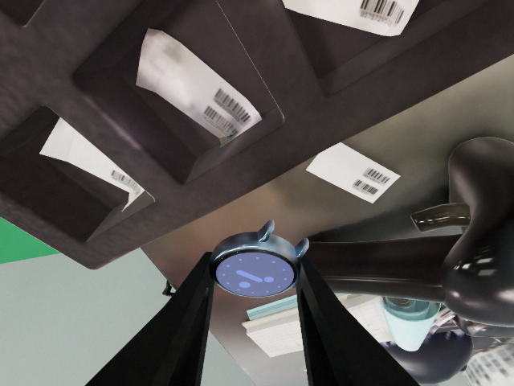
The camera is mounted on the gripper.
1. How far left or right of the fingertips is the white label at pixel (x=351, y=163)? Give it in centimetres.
right: 6.4 centimetres
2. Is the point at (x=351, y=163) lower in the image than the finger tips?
no
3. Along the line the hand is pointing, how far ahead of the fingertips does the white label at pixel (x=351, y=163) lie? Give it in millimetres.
around 64 millimetres
